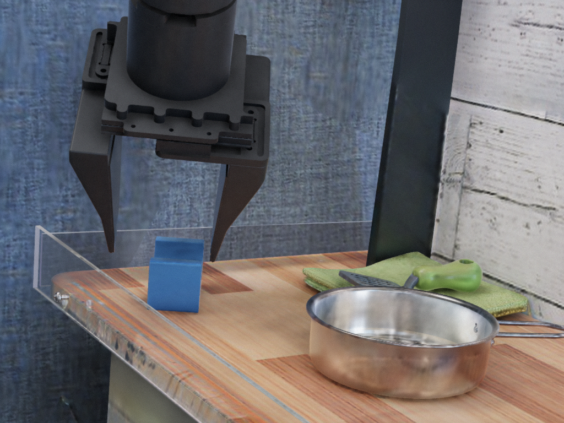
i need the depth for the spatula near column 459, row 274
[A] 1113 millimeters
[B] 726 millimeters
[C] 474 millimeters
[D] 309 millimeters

B

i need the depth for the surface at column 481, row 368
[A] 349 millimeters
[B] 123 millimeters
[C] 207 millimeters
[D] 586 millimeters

D

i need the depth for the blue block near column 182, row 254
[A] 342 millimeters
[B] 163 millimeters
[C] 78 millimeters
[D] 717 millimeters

D

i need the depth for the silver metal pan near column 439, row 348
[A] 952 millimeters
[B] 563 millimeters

B

